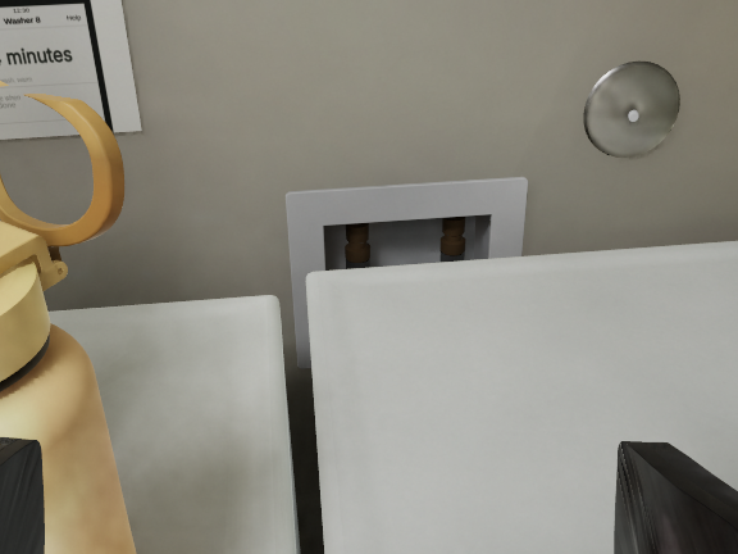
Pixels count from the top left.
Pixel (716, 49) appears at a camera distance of 83.6 cm.
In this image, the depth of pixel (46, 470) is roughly 23.7 cm.
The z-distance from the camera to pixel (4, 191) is 27.2 cm.
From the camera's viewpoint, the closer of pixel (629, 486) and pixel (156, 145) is pixel (629, 486).
